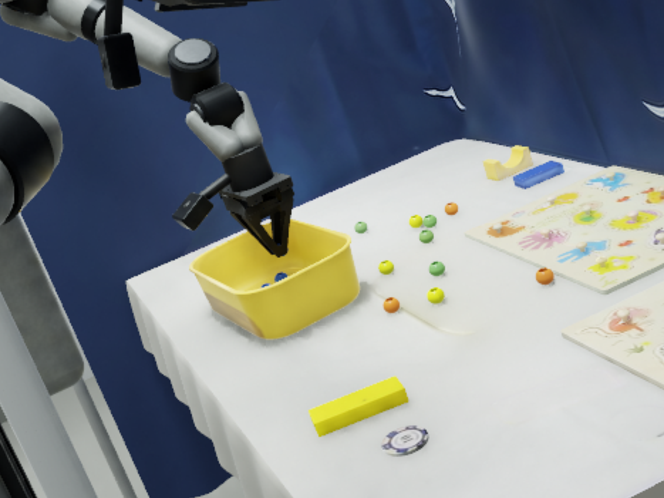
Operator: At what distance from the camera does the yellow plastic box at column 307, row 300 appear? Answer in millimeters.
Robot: 1101 millimeters
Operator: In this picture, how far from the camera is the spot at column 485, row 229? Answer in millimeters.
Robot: 1209 millimeters
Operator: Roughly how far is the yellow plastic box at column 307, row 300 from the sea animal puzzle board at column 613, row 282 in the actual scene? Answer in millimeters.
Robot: 334 millimeters
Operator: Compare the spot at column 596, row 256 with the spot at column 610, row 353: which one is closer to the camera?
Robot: The spot at column 610, row 353
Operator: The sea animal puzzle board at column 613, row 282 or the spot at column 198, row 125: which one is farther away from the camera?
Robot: The spot at column 198, row 125
